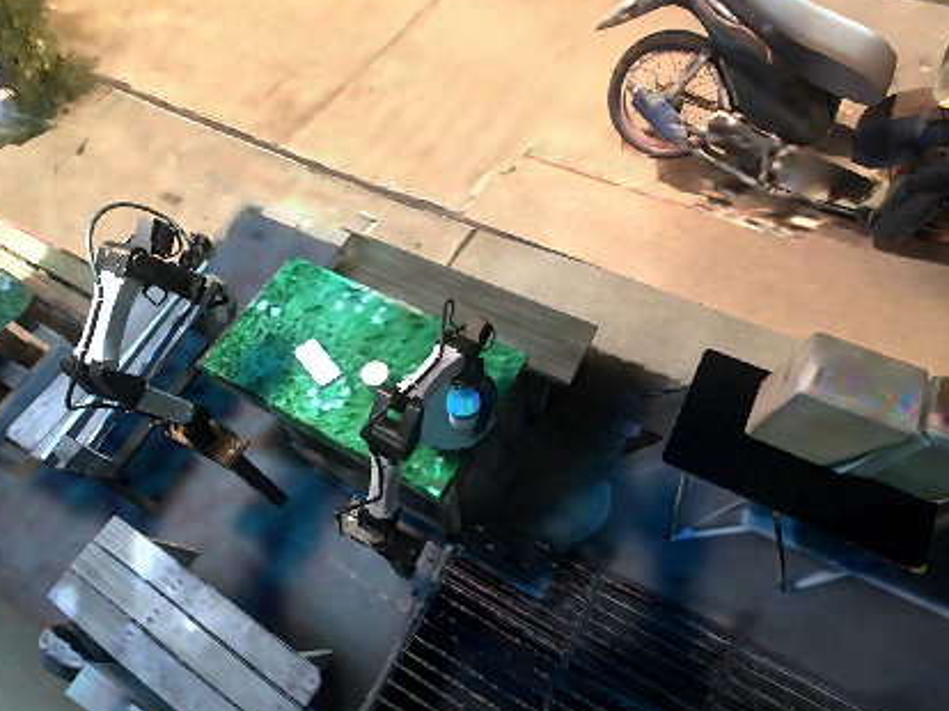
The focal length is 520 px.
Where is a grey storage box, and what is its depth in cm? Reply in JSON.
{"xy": [908, 420], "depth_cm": 123.2}
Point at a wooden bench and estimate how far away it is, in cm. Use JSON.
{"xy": [124, 615], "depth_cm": 143.7}
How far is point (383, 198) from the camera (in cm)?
266.2
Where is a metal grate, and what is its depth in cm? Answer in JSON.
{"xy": [725, 661], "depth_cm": 167.3}
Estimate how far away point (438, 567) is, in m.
1.817
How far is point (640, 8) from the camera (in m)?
2.070
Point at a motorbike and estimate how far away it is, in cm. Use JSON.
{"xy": [748, 24], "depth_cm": 189.2}
